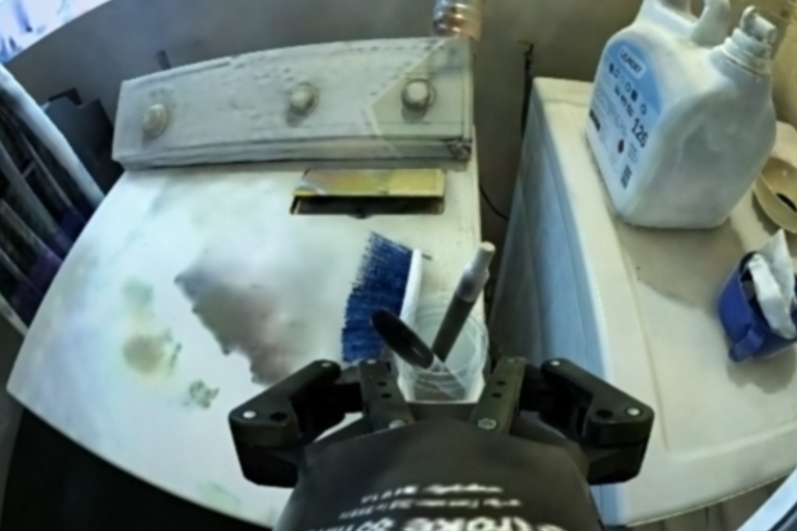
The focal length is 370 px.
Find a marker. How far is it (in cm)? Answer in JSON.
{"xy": [413, 350], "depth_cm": 14.4}
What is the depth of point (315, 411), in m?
0.14
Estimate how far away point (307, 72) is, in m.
0.54
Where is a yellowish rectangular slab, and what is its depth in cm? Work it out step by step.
Position in the image: (420, 182)
Edge pixels: (299, 183), (444, 183)
Size in pixels = 444 - 299 = 145 px
Physical size ≈ 21.5 cm
Distance from the camera = focal length * physical size / size in pixels = 370 * 21.5 / 145 = 54.9 cm
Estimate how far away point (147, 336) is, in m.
0.37
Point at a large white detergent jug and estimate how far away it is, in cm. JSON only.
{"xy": [704, 103], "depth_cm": 25.3}
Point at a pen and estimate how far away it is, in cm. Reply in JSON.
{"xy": [474, 286], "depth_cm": 14.7}
